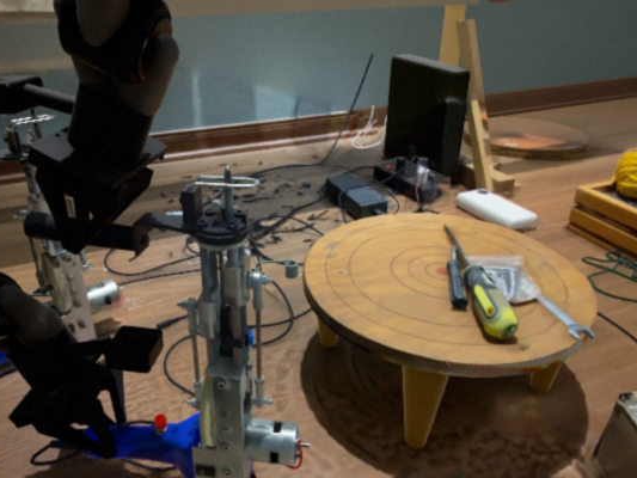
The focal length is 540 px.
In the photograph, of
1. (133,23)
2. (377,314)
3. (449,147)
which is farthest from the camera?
(449,147)

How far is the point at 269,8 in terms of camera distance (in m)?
1.048

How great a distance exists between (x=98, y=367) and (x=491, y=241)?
521mm

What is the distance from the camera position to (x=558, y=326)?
0.580 meters

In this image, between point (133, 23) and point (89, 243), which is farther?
point (89, 243)

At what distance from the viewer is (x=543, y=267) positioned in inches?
27.21

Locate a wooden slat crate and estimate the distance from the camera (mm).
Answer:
(593, 219), 1074 mm

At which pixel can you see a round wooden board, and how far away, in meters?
(515, 146), 1.514 meters

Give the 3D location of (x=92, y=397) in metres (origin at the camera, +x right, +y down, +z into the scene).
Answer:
(-0.211, 0.148, 0.496)

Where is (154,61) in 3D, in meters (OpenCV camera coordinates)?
(-0.104, -0.113, 0.339)

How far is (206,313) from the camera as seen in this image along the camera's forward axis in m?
0.448

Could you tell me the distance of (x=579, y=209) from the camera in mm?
1101

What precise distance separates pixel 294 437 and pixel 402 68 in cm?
106.5

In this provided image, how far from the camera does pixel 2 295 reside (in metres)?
0.434

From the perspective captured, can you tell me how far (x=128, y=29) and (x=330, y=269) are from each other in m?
0.412

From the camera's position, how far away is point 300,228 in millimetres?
1095

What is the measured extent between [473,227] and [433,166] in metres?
0.548

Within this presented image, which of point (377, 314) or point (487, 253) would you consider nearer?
point (377, 314)

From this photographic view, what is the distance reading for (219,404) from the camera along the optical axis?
18.86 inches

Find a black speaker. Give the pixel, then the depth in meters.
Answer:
[441, 122], 1.251 meters

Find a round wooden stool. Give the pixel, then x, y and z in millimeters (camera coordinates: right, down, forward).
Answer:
(355, 288), at (43, 58, 636)
